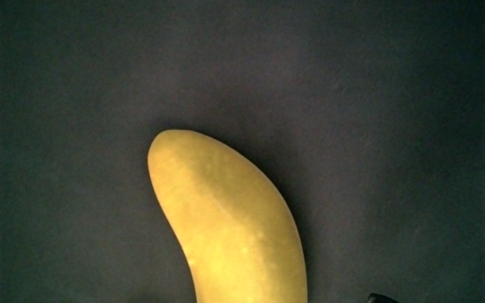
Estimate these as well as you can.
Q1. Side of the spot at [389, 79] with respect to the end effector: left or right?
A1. right

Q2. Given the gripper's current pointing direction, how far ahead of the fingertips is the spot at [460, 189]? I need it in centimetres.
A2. roughly 1.8 cm

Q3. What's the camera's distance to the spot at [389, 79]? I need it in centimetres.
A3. roughly 14.6 cm

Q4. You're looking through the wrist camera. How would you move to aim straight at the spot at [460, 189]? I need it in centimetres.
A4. 5.9 cm right and 2.7 cm up

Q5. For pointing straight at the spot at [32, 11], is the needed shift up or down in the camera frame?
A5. up

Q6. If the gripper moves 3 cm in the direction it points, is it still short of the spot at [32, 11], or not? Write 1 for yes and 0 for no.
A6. 0

